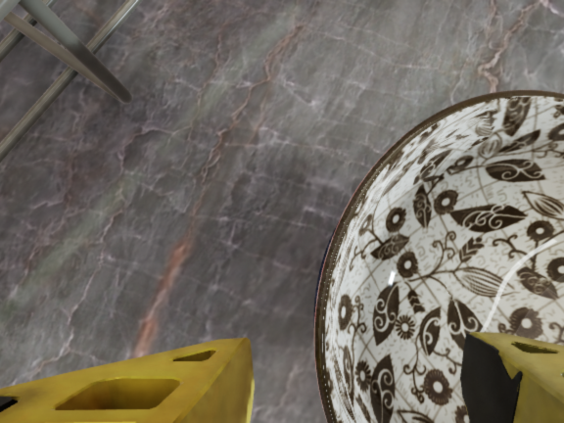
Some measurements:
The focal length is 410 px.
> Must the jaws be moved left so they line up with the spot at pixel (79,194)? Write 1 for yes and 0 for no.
1
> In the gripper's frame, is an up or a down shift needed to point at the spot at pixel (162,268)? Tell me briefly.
Go down.
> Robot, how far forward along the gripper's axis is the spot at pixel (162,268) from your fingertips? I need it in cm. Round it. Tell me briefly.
That'd be 9cm.
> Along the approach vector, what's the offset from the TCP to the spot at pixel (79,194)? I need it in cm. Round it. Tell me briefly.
I'd say 10cm.
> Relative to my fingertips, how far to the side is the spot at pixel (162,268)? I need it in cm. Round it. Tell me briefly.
Probably 7cm to the left.
